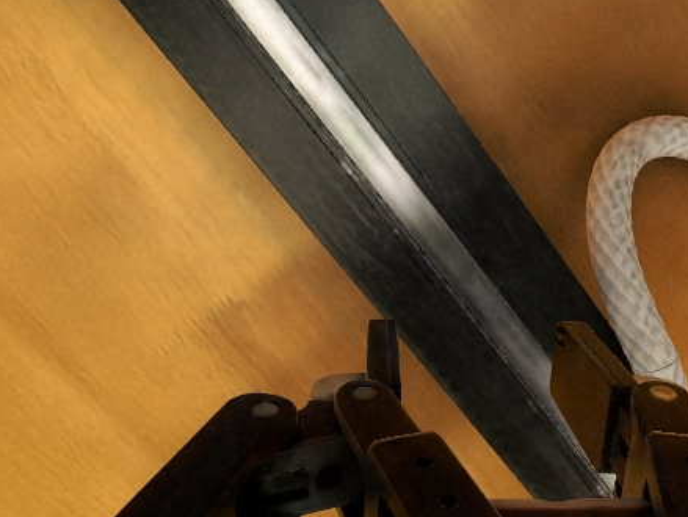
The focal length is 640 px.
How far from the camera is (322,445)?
0.375 ft

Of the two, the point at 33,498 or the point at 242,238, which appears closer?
the point at 242,238

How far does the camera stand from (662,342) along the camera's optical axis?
0.228m

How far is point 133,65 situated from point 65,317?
0.374ft

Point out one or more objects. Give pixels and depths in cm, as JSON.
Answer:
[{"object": "white rope", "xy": [644, 359], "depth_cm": 22.9}]

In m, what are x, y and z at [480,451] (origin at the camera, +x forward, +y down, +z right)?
(0.311, 0.097, 0.068)

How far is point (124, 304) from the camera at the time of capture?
0.294m

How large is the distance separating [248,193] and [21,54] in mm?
104

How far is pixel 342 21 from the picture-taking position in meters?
0.219

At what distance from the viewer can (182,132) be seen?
281mm

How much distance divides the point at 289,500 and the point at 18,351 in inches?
8.92

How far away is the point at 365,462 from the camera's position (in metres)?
0.101

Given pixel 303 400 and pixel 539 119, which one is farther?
pixel 303 400

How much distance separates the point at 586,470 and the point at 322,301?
0.136m

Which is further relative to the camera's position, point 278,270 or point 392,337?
point 278,270

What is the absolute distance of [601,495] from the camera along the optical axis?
0.254 metres

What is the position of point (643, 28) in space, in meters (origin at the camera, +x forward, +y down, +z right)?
(0.276, -0.101, 0.131)

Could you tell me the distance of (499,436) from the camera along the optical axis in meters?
0.249
